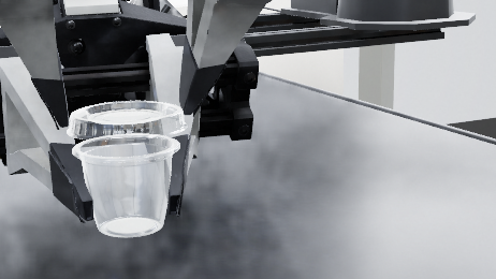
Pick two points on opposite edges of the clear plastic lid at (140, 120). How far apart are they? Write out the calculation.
Physical size ~ 4.4 cm
Opposite edges: (70, 120), (184, 120)
Size in pixels = 184 - 70 = 114 px
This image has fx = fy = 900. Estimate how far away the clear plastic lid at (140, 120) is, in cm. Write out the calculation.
Depth = focal length * physical size / size in pixels = 900 * 4.4 / 114 = 34.7 cm
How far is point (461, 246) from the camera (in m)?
0.34
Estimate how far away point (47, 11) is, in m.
0.30
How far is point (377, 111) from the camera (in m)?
0.58
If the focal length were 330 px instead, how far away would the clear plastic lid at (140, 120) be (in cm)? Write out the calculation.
Depth = focal length * physical size / size in pixels = 330 * 4.4 / 114 = 12.7 cm
